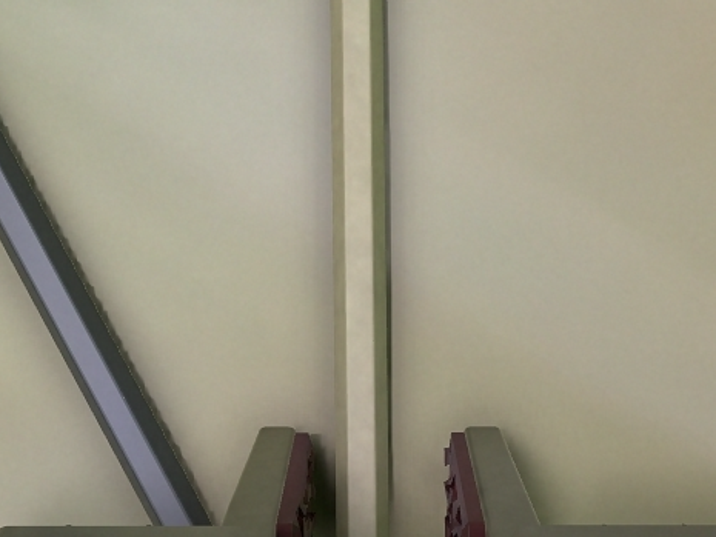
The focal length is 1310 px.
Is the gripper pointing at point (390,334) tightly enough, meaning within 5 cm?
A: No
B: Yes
B
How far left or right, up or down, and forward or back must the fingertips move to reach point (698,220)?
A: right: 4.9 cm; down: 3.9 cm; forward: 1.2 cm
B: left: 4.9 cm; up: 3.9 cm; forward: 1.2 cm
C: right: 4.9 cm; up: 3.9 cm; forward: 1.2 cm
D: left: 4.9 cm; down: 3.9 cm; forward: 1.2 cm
C
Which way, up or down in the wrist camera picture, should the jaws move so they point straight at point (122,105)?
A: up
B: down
A
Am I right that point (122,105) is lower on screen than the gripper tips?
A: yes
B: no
B
